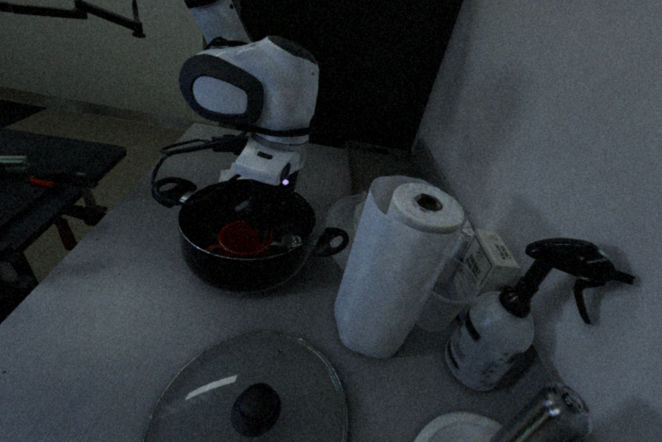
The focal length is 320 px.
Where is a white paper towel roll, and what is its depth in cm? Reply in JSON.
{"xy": [375, 302], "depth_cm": 47.2}
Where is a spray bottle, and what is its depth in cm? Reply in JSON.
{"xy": [485, 351], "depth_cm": 48.8}
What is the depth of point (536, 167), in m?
0.60
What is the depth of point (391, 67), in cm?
111.6
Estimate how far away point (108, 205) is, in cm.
190.6
